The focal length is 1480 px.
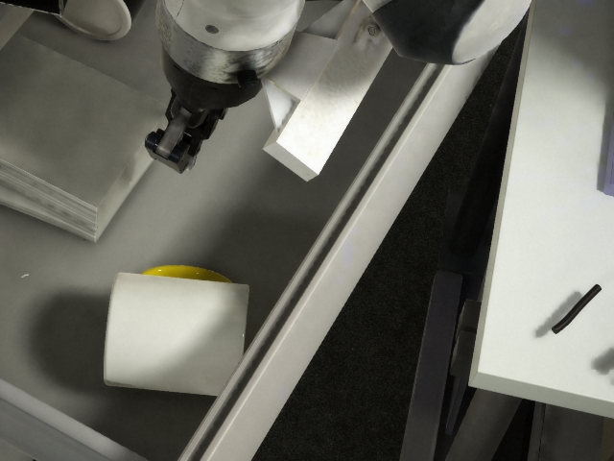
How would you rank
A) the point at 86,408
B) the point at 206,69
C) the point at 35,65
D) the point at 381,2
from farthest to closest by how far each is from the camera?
the point at 35,65 > the point at 86,408 > the point at 206,69 > the point at 381,2

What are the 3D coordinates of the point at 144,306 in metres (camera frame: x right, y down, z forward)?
(-0.112, 0.053, 1.024)

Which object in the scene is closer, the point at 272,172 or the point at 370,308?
the point at 272,172

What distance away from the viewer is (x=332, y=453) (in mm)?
1823

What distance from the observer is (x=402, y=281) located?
1.960 m

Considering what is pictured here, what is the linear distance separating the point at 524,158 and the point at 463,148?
925 mm

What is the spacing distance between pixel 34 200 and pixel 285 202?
0.643ft

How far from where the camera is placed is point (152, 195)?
45.92 inches

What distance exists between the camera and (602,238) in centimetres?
112.9

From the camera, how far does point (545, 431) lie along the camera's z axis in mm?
1665

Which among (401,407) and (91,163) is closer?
(91,163)

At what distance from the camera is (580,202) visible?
3.753ft

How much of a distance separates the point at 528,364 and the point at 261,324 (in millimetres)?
201

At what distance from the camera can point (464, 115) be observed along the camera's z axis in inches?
83.12

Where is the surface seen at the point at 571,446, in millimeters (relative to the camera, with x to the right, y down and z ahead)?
(293, 239, 1645)

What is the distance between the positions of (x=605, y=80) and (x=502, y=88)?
1.334 feet

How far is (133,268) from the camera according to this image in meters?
1.131
